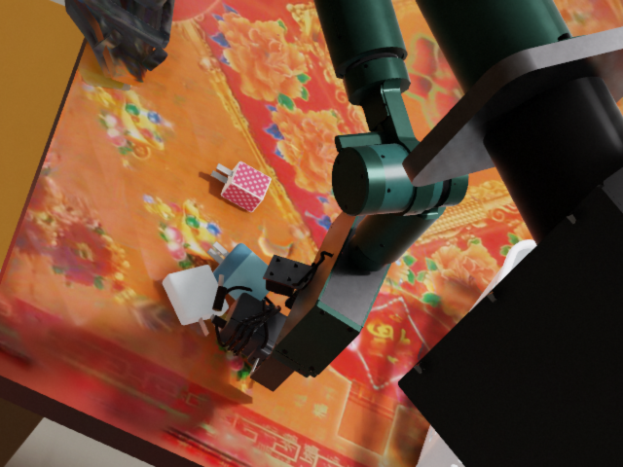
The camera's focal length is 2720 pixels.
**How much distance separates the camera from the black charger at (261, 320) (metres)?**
I'd estimate 2.37 m.

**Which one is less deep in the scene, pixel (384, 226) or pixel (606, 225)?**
Pixel (606, 225) is in front.

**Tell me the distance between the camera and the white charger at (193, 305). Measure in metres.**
The white charger at (193, 305) sits about 2.36 m away.

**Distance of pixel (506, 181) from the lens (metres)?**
1.79 m or so.

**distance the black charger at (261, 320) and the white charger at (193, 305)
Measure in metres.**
Best guess: 0.06 m.

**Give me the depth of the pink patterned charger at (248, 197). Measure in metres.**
2.44 m.

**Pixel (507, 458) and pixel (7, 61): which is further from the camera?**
It's pixel (7, 61).

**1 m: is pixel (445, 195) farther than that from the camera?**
Yes

